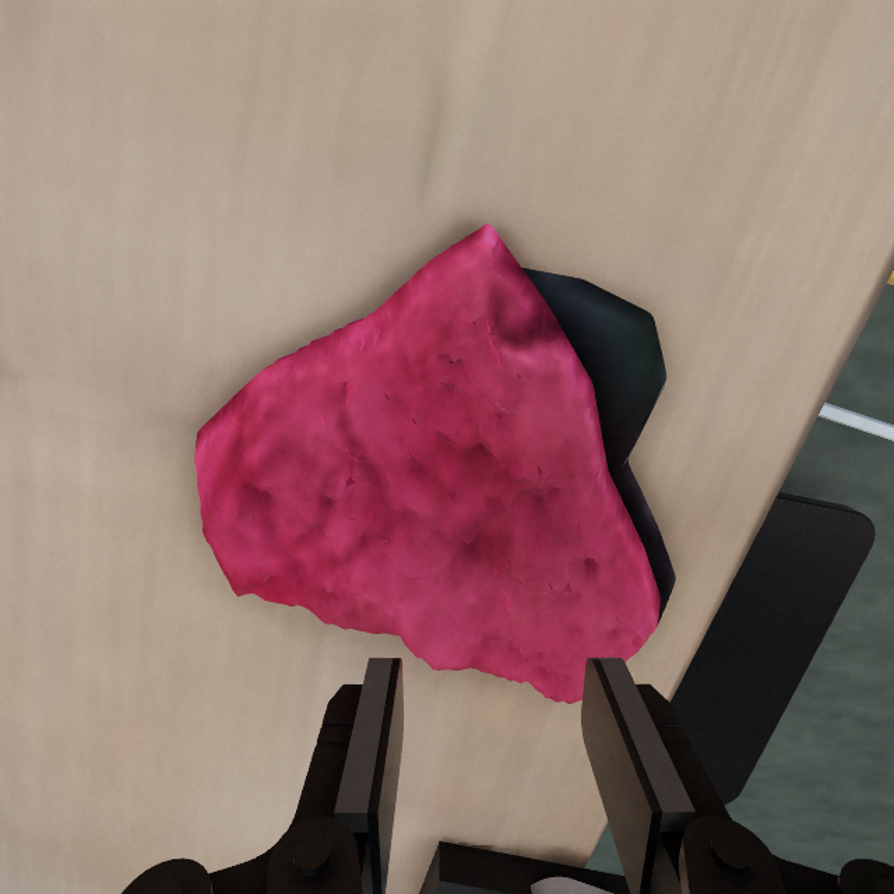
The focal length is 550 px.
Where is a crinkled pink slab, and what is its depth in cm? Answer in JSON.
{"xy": [370, 460], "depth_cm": 17.8}
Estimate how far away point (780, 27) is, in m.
0.162
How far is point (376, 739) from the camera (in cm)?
9.5
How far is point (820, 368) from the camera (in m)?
0.196
